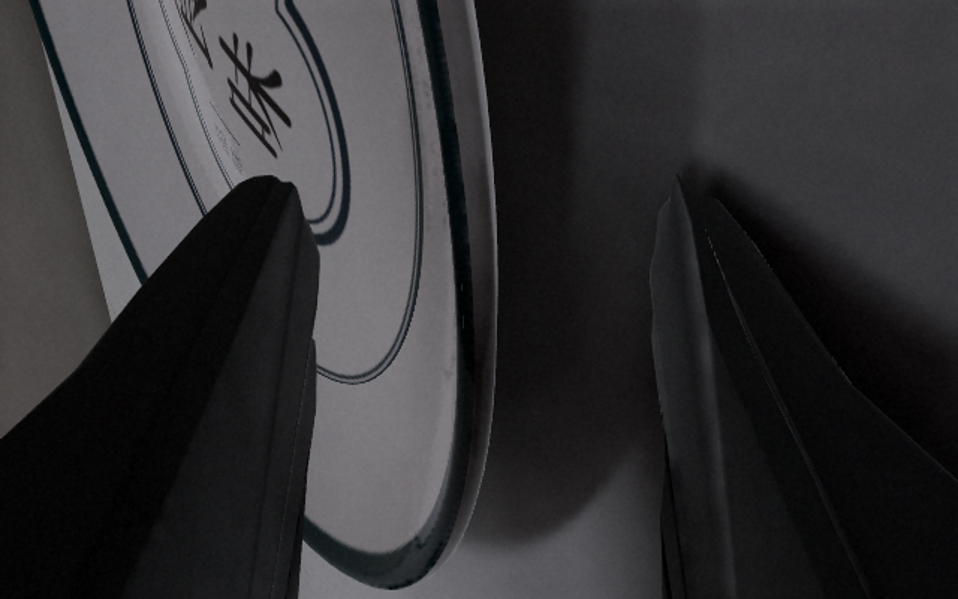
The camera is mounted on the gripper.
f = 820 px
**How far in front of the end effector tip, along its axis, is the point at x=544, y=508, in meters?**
0.012

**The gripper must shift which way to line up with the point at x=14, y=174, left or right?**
left

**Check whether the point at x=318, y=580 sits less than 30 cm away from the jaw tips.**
Yes.

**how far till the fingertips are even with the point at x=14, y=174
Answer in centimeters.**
31.1

